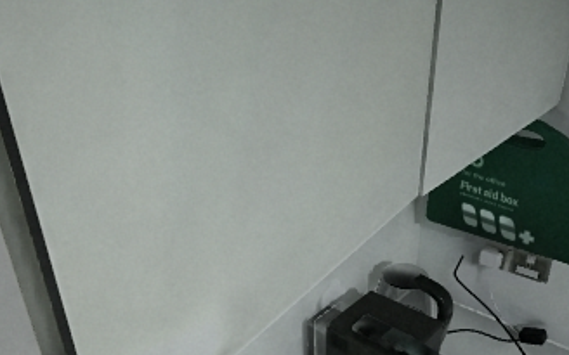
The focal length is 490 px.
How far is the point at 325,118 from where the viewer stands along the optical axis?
52.0 centimetres

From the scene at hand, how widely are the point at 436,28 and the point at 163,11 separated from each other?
0.487 m

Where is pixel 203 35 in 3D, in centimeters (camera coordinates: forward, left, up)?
(35.4, 5.9, 10.1)

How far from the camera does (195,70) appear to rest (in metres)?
0.353

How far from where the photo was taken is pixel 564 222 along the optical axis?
1.215 metres

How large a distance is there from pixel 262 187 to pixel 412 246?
47.33 inches

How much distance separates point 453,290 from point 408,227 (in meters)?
0.251

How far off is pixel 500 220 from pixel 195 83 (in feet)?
3.713

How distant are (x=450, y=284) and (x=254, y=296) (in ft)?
4.045

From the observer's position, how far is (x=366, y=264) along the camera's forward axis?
1374 mm

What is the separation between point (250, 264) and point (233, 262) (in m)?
0.028

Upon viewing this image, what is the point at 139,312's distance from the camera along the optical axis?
1.151 ft

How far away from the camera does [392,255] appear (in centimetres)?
148.3

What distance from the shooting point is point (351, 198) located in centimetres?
61.1

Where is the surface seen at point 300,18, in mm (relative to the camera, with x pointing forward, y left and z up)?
(449, -11, 139)

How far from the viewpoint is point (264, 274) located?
48.5cm

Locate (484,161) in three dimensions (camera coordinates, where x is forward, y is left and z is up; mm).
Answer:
(1284, -470, 33)

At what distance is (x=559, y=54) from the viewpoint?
1.125m
